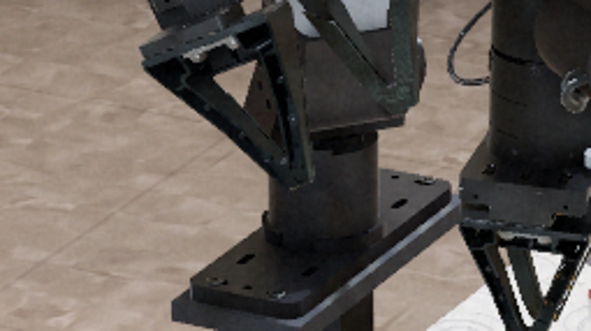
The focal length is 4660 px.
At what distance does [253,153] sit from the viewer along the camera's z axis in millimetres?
1943

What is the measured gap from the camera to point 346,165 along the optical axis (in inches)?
101.53

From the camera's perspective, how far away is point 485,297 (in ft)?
8.422

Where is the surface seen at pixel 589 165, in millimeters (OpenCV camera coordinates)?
(145, 0, 2292)

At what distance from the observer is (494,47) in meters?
2.294

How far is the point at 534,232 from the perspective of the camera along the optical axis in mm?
2296

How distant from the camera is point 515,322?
234.1 centimetres

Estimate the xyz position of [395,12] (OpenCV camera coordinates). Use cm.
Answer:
(4.3, -6.6, 201.0)

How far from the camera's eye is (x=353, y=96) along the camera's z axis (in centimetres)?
254.2

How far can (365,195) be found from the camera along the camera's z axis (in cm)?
259.3

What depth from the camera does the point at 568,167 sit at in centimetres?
229.9

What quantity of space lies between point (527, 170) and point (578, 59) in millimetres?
105

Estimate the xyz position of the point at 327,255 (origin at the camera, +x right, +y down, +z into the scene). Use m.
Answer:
(0.018, 0.050, 2.591)
